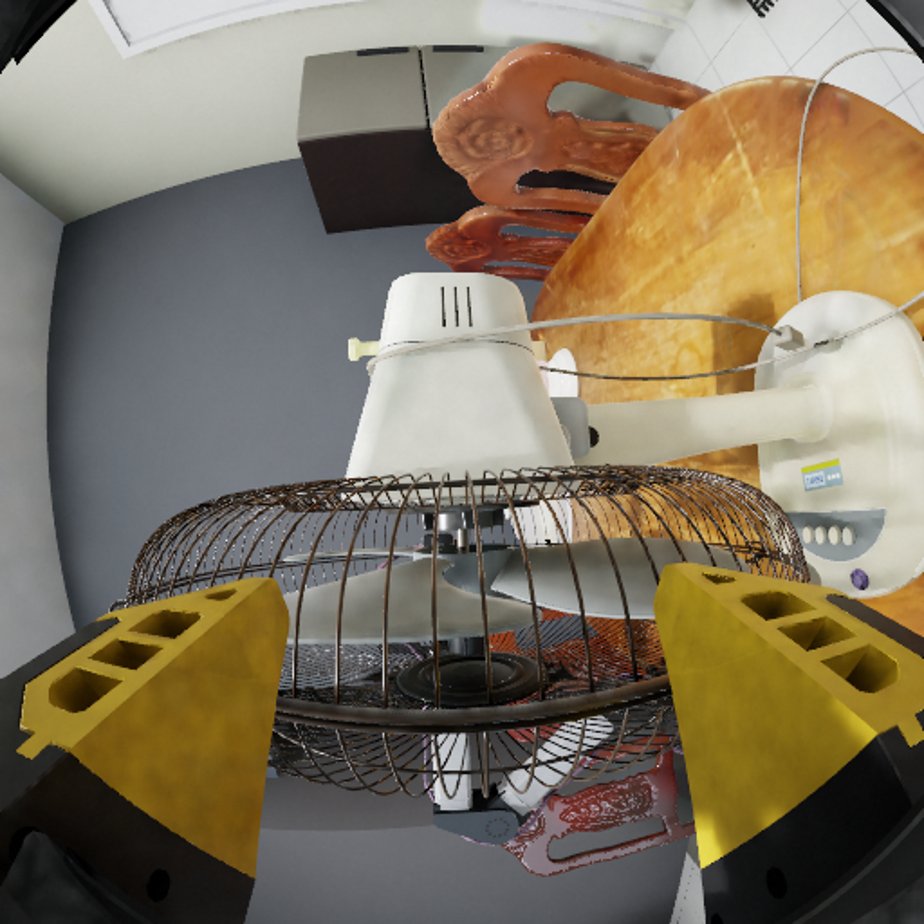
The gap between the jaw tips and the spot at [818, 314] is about 41.6 centimeters.
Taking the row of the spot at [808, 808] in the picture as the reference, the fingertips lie above it.
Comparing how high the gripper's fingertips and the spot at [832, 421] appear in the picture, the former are lower.
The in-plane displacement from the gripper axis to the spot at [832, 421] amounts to 31.2 centimeters to the right and 4.9 centimeters down.
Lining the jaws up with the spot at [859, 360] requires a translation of 31.6 centimeters to the right and 1.0 centimeters up.
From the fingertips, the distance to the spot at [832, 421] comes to 38.3 centimeters.
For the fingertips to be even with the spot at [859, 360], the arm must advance 20.8 centimeters.
